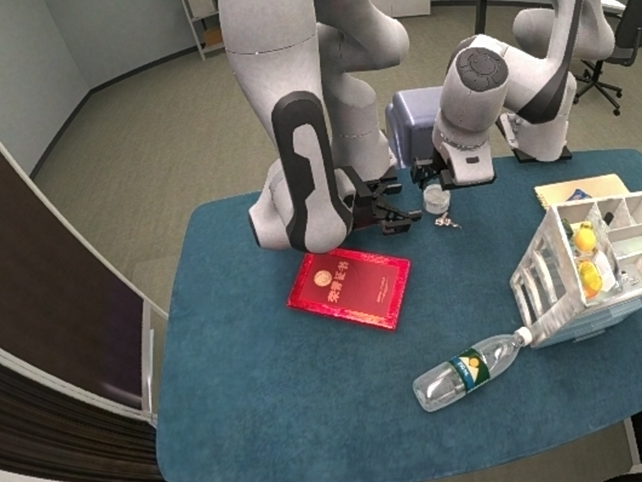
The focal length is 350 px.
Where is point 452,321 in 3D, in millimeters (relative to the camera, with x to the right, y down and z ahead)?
(241, 150, 606)

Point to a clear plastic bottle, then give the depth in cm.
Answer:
[485, 359], 49.2 cm

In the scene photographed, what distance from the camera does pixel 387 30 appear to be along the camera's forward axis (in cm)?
54.4

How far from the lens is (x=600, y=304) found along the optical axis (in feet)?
1.188

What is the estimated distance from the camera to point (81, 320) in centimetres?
93.0

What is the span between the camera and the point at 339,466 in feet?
1.628

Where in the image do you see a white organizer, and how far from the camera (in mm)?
(556, 320), 442 mm

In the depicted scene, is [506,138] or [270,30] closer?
[270,30]

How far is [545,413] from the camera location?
1.518 ft

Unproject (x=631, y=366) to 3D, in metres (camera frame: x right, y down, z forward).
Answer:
(0.587, 0.244, 0.452)

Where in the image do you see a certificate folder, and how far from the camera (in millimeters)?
(356, 288), 675 millimeters

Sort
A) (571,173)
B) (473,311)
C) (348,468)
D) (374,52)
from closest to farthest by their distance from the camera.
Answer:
1. (348,468)
2. (374,52)
3. (473,311)
4. (571,173)

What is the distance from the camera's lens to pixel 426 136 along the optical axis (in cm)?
96.1

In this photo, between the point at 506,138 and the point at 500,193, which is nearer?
the point at 500,193

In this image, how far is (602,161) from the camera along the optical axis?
753 mm

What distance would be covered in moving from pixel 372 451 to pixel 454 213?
526 mm

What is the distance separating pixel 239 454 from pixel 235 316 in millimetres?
280

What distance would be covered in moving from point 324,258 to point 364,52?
1.364 feet

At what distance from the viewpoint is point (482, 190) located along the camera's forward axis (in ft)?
2.532

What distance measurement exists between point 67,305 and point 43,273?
0.129 meters
